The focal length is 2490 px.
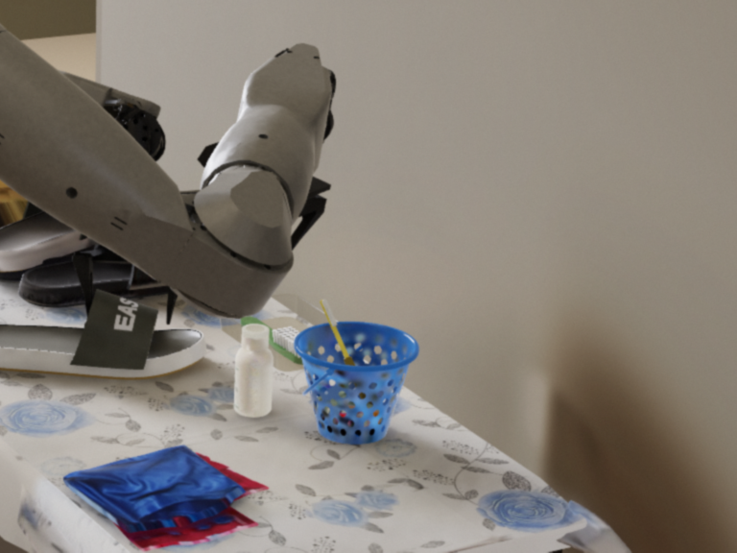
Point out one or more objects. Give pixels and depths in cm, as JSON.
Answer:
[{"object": "blue cloth", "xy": [185, 494], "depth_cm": 259.0}, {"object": "white bottle", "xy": [254, 379], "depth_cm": 281.4}, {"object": "blue basket", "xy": [377, 379], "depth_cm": 273.2}]

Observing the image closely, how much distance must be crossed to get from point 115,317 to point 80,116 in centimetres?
66.7

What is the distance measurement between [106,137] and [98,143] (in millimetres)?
11

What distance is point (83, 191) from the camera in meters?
2.26

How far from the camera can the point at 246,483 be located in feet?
8.73

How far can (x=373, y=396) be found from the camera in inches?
108.03

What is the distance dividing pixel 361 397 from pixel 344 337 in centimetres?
7.5

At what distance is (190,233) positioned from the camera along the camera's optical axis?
2270 millimetres

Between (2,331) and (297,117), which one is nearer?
(297,117)

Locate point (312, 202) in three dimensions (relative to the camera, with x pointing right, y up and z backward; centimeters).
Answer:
(-6.3, 8.4, -279.4)

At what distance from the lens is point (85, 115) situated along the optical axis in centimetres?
227.8

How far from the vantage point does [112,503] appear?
8.414 ft

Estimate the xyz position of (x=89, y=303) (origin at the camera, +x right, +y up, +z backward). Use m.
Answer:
(-0.328, -0.032, -2.927)

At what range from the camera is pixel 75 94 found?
2.29 meters

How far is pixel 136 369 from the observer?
2908 millimetres

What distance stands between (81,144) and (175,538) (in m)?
0.47

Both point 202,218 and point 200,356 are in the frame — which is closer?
point 202,218
